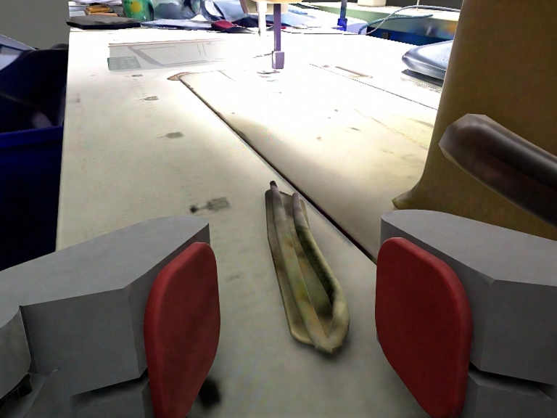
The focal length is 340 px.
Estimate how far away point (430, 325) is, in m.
0.063
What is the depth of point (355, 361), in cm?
10.3
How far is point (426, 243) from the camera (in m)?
0.067
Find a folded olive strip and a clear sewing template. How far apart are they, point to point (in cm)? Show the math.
Folded olive strip: at (302, 269), depth ≈ 13.1 cm
Clear sewing template: at (183, 55), depth ≈ 47.5 cm
Gap across the image ≈ 27.6 cm
Depth gap = 47.5 - 13.1 = 34.4 cm
Straight-line distance = √(gap across the image² + depth gap²) = √(27.6² + 34.4²) = 44.1 cm
